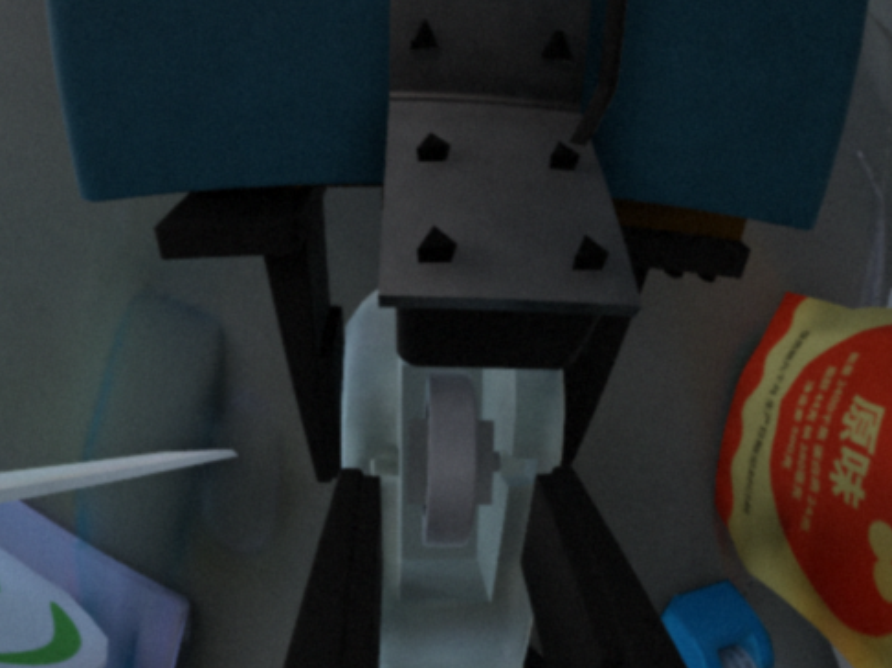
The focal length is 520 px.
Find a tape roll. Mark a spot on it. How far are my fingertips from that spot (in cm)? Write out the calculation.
Where the fingertips would meet: pixel (455, 522), depth ~ 9.5 cm
Tape roll: pixel (459, 402), depth ~ 10.2 cm
Forward = object depth - fingertip depth = 10.2 - 9.5 = 0.7 cm
Right of the fingertips ~ 0.1 cm
Down from the fingertips ~ -2.2 cm
Distance = sqrt(forward**2 + right**2 + down**2) = sqrt(0.7**2 + 0.1**2 + (-2.2)**2) = 2.3 cm
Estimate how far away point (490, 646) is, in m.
0.122
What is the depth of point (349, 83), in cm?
6.5
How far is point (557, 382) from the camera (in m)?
0.102
